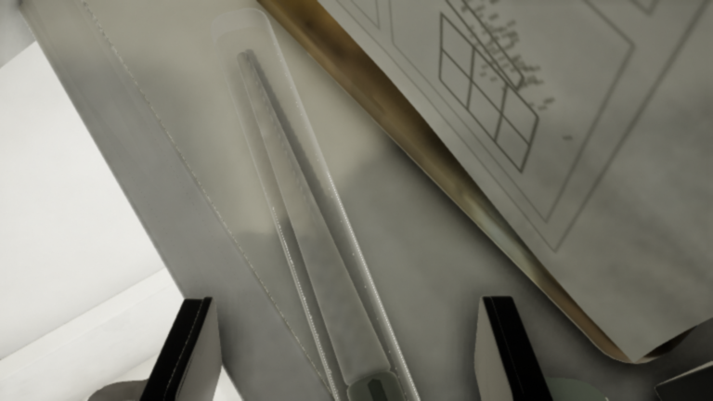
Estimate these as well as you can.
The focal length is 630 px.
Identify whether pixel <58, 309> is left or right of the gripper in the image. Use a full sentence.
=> Relative to the end effector, pixel <58, 309> falls on the left.
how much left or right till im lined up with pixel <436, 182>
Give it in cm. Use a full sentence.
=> The side offset from the fingertips to pixel <436, 182> works out to 2.4 cm to the right.
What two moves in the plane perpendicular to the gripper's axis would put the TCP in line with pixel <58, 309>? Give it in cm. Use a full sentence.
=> The sideways and vertical offset from the gripper's axis to pixel <58, 309> is 24.1 cm to the left and 20.2 cm down.
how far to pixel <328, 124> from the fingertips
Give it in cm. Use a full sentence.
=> The Euclidean distance from the gripper fingertips to pixel <328, 124> is 6.0 cm.
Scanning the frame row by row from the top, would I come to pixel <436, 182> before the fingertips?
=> Yes.
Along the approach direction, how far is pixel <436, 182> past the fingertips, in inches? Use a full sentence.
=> In the gripper's forward direction, the gap from the tips to pixel <436, 182> measures 1.3 in.
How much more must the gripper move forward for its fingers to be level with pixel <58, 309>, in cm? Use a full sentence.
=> Counting only the direction the gripper points, pixel <58, 309> is ahead of the jaw tips by 30.3 cm.
